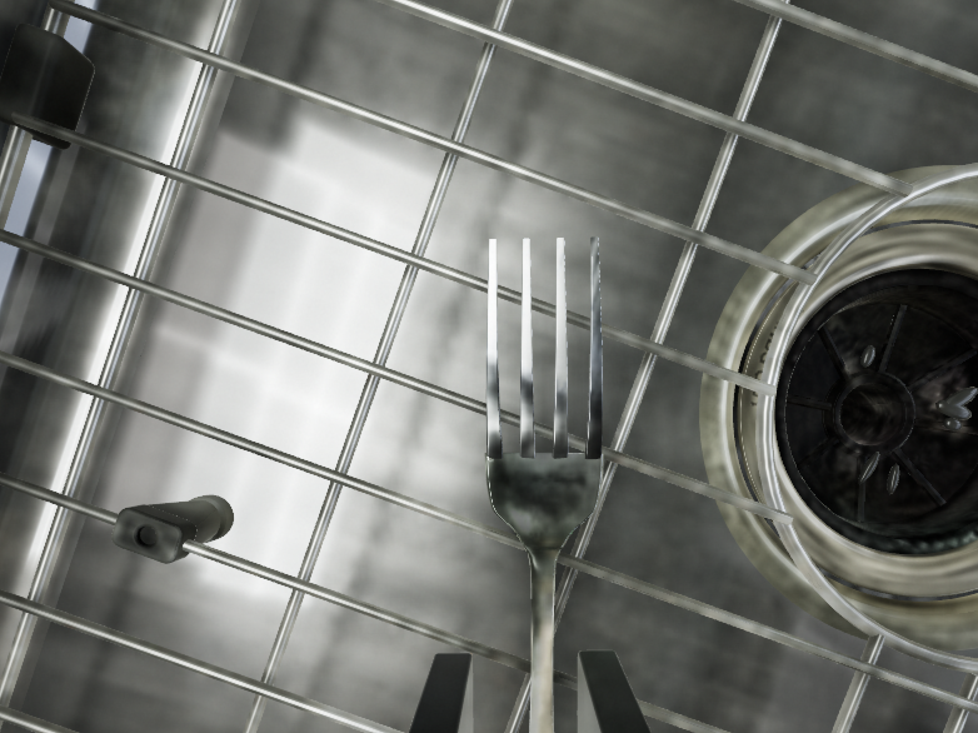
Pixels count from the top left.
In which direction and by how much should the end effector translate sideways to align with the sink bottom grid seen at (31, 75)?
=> 0.112 m to the left or so.
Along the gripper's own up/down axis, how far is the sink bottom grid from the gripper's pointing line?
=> Approximately 0.133 m up.
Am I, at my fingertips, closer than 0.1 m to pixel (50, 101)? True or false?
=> false
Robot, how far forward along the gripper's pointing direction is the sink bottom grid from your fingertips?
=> About 0.026 m along the axis.
